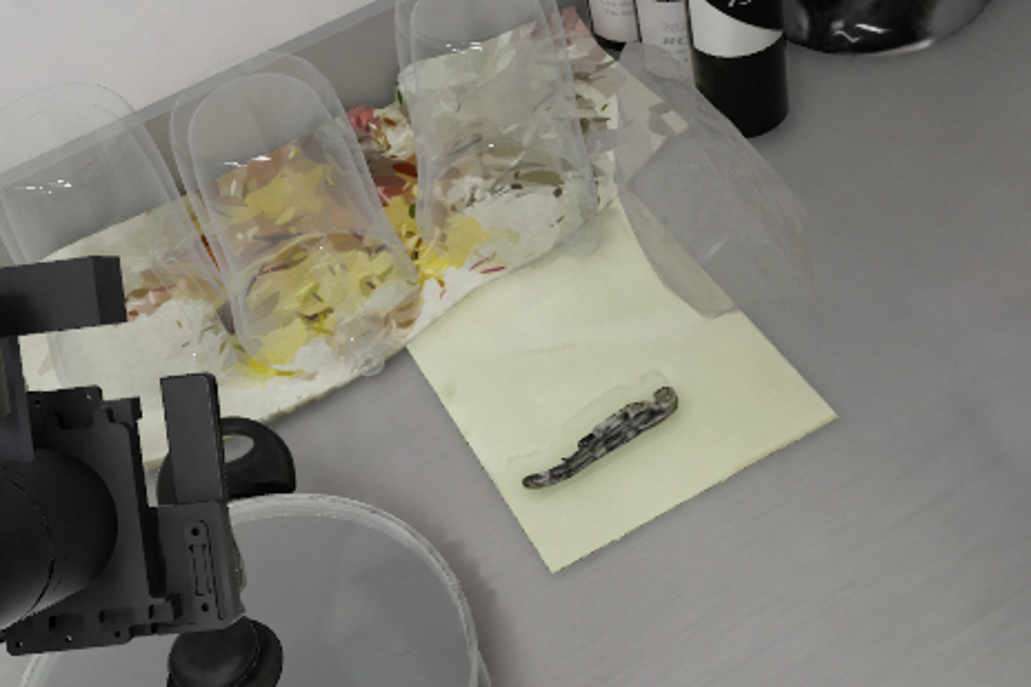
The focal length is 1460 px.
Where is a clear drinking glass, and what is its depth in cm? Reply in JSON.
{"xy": [229, 138], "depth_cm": 89.6}
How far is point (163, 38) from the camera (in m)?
1.110
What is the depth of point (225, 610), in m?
0.573
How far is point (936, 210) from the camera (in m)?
1.059
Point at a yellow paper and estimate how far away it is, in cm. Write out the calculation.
Pixel: (545, 372)
Opposite edges: (482, 466), (710, 318)
Size in the image = √((710 − 482)² + (466 − 318)²) = 272 px
Actual size ≈ 19.1 cm
Distance from the camera = focal length × actual size ÷ size in the image = 1460 × 19.1 ÷ 272 = 102.5 cm
